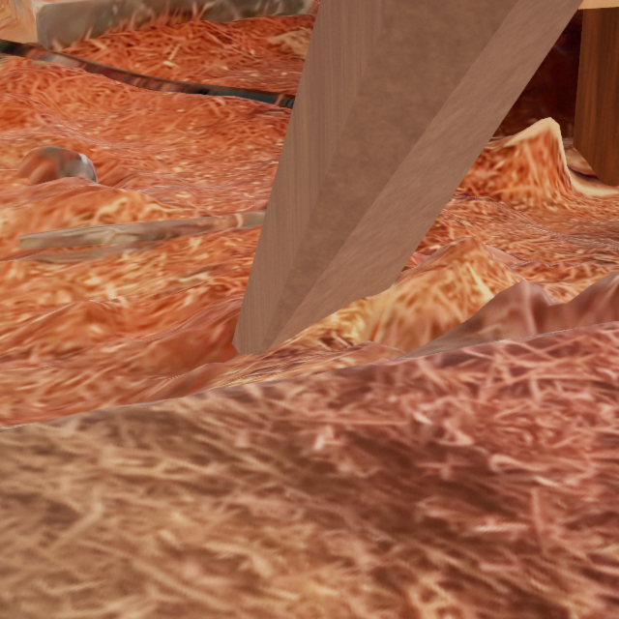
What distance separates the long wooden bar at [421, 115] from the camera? Approx. 44.0 inches.
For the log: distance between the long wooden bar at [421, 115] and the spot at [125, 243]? Approx. 20.9 inches.
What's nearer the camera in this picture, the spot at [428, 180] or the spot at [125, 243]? The spot at [428, 180].
